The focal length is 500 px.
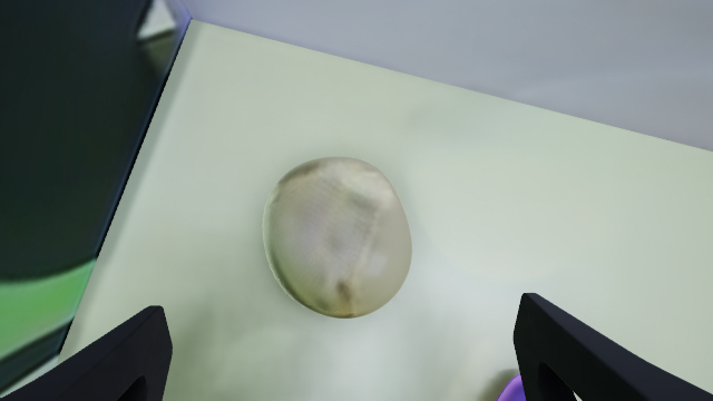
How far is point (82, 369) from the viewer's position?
0.080 metres

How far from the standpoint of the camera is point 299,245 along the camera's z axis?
15.9 centimetres

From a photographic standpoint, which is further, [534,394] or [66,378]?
[534,394]

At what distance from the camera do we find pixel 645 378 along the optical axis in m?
0.072

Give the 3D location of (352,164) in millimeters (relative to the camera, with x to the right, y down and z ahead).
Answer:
(-1, -12, 167)

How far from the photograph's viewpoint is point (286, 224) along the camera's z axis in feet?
0.530

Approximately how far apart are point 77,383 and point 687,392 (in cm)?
8.8

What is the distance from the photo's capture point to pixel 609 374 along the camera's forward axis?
75 millimetres

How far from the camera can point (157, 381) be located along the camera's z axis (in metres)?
0.106

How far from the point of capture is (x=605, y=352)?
8.0 centimetres

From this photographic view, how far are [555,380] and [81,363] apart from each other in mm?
87

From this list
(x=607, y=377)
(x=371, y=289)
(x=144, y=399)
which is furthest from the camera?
(x=371, y=289)

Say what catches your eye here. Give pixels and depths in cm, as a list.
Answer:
- stone (322,236): 15.7 cm

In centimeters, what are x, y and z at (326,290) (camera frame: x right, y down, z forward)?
(-0.9, 2.8, 15.4)

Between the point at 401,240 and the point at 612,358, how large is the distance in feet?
0.272

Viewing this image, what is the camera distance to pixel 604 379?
7.6 cm

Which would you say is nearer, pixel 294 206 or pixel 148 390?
pixel 148 390
